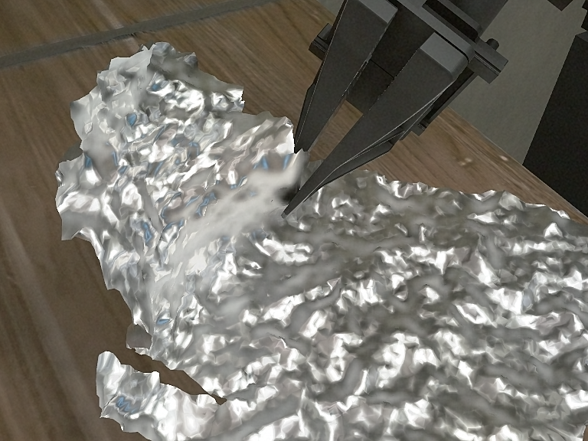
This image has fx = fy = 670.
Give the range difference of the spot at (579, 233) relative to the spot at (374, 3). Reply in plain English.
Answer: The extra depth of the spot at (579, 233) over the spot at (374, 3) is 4.8 in.
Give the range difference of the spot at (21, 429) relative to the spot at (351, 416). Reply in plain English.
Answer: The extra depth of the spot at (21, 429) over the spot at (351, 416) is 2.1 in.
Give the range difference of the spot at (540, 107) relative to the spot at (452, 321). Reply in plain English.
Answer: The extra depth of the spot at (540, 107) over the spot at (452, 321) is 51.6 in.
